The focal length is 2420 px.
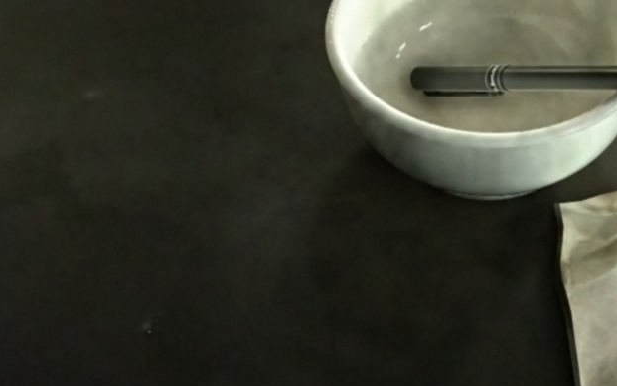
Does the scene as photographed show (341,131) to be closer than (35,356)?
No

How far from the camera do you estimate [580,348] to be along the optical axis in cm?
91.7

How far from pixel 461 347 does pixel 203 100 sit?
0.174 meters

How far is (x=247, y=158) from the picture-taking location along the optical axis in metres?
1.002

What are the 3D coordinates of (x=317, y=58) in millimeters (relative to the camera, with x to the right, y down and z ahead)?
(4, -58, 1044)

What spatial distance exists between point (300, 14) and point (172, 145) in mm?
97

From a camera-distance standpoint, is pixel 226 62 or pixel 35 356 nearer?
pixel 35 356

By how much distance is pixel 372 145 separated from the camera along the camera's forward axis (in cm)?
96.3

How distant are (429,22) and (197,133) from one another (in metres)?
0.109

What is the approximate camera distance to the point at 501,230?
0.970 meters

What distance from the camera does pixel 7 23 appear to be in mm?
1065

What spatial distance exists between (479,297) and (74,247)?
164 millimetres

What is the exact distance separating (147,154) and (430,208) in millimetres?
121

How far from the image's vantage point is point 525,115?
1006 millimetres

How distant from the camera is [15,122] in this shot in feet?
3.349

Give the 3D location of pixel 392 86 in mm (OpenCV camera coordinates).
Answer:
(35, -45, 1009)

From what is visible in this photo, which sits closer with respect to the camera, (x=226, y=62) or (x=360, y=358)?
(x=360, y=358)

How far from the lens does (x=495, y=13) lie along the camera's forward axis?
1.023m

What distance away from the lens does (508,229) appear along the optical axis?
3.185 ft

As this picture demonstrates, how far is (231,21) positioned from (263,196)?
108 millimetres

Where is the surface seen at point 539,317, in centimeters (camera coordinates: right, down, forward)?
(9.0, 4.8, 93.8)
